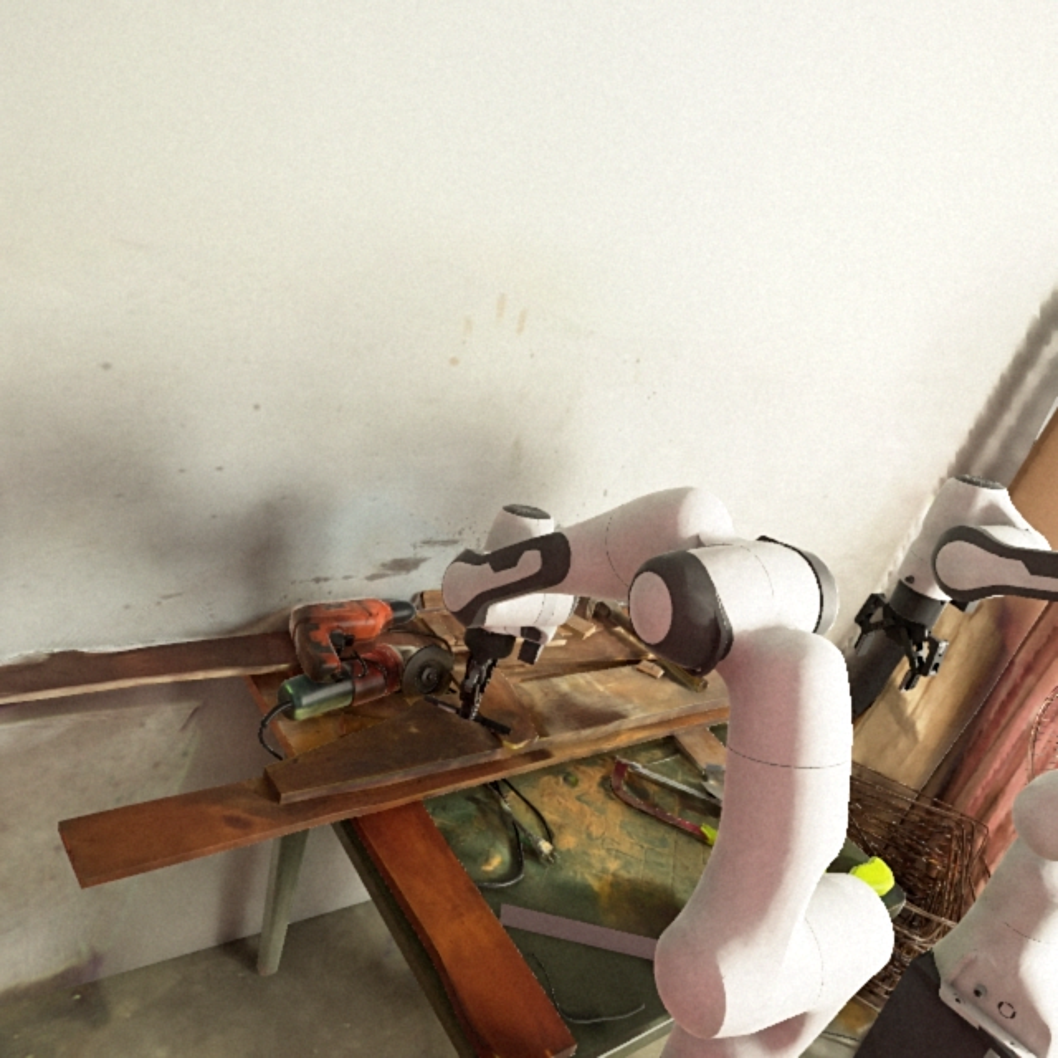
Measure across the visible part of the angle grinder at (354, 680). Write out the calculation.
True size ≈ 29.3 cm
Endpoints: (277, 693), (454, 665)
Size in the image = √((454 - 277)² + (693 - 665)²) = 179 px
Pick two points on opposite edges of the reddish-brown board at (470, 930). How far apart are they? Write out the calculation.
True size ≈ 10.1 cm
Endpoints: (429, 956), (494, 915)
Size in the image = √((494 - 429)² + (956 - 915)²) = 77 px
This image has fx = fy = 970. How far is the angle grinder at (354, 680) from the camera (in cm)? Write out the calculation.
Distance from the camera = focal length × true size / size in the image = 970 × 29.3 / 179 = 158.8 cm
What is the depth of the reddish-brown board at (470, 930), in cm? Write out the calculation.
Distance from the camera = focal length × true size / size in the image = 970 × 10.1 / 77 = 127.2 cm
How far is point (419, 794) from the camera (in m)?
1.378
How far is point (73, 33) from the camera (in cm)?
105.9
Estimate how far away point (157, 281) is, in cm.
123.4
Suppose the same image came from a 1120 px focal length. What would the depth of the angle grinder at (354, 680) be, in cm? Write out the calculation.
Distance from the camera = focal length × true size / size in the image = 1120 × 29.3 / 179 = 183.3 cm
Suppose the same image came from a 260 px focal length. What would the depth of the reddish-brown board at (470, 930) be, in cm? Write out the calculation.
Distance from the camera = focal length × true size / size in the image = 260 × 10.1 / 77 = 34.1 cm
